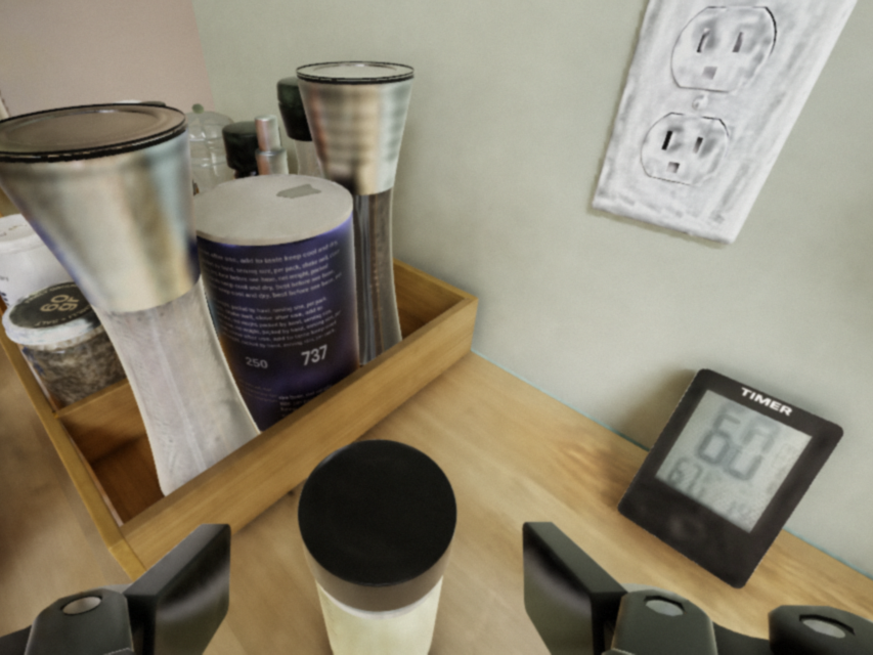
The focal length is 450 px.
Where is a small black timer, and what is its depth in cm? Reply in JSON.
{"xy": [718, 463], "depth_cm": 22.0}
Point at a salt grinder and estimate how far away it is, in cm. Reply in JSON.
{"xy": [176, 392], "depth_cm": 20.2}
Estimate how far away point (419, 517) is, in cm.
13.6
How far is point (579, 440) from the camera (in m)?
0.29
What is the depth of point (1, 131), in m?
0.14
